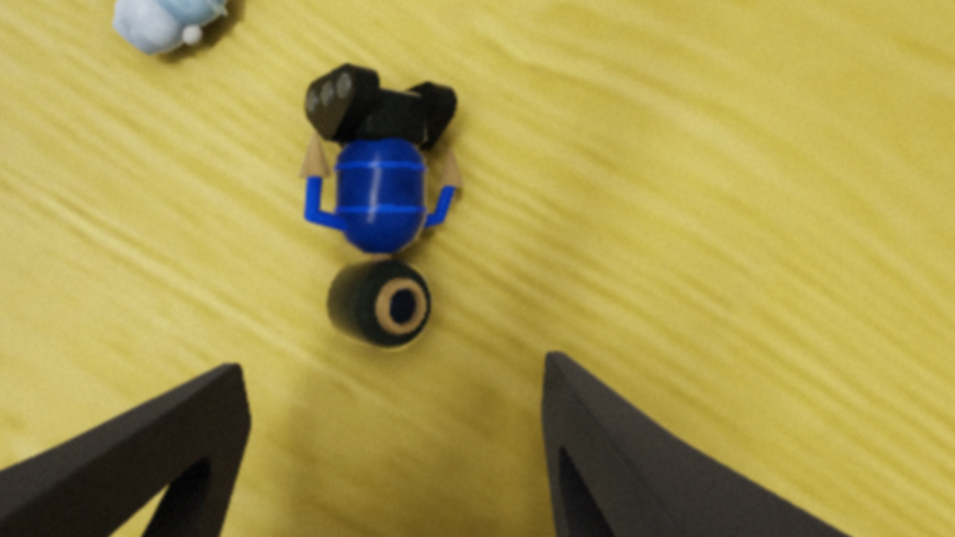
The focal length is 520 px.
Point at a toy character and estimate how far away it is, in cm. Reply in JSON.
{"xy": [362, 307], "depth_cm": 11.0}
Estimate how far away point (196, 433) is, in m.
0.07
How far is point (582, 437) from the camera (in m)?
0.06
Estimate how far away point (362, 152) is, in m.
0.11
